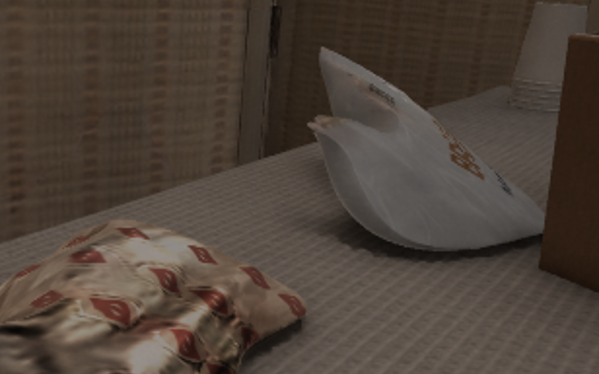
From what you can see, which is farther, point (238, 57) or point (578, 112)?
point (238, 57)

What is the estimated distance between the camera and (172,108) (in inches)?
31.21

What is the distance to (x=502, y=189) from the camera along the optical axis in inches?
20.15

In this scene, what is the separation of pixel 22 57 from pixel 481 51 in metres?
0.845

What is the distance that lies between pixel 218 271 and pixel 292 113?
993 mm

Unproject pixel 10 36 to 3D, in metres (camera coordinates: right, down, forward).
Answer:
(-0.238, -0.124, 0.667)

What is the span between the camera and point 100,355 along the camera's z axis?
0.249 meters

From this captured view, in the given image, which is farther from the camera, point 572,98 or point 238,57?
point 238,57

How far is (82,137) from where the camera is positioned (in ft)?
2.406

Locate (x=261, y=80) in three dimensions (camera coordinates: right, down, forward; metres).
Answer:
(-0.042, -0.106, 0.856)

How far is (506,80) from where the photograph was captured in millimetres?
1373

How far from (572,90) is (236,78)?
46.4 centimetres

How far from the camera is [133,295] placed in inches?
11.23

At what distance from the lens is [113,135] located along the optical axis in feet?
2.477

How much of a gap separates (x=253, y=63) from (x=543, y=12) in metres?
0.340

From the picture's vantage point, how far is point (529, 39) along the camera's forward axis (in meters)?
0.988

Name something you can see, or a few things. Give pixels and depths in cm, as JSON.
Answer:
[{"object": "bread package", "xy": [454, 201], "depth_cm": 46.8}]
